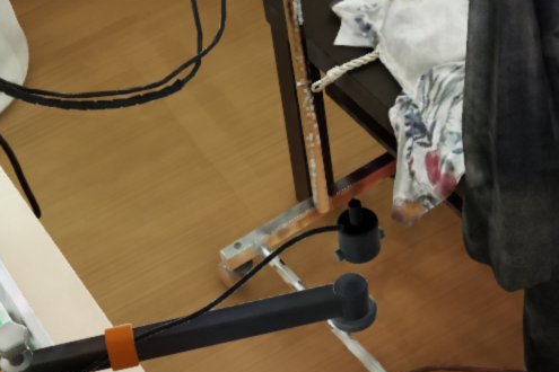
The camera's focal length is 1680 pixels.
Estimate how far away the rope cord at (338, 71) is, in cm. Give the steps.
Actual size ≈ 10.6 cm
Edge pixels: (311, 87), (376, 50)
Size in the image = √((376 − 311)² + (87 − 50)²) = 75 px
Distance = focal length × actual size ÷ size in the image = 1680 × 10.6 ÷ 75 = 237.4 cm
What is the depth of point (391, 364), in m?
2.570
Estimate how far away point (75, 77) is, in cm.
316.0
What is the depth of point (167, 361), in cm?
264.7
